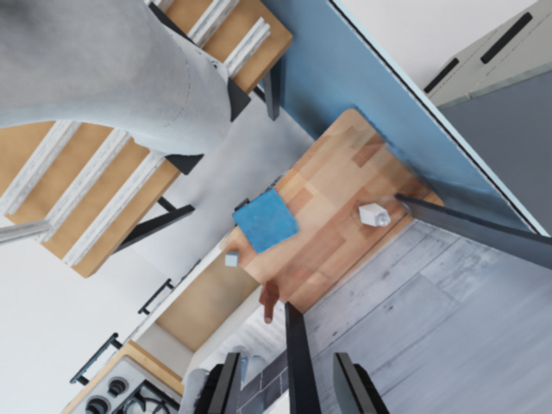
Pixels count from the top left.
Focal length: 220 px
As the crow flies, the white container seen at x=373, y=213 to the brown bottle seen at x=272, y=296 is 24.9 cm.
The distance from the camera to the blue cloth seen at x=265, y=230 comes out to 45.2 cm.
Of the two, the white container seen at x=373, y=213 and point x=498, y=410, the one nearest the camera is point x=498, y=410.
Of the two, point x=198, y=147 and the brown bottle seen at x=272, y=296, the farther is the brown bottle seen at x=272, y=296.
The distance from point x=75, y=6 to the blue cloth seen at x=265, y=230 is 37.8 cm.
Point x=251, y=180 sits 96.7 cm from the camera.
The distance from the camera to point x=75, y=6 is 12.7 cm.
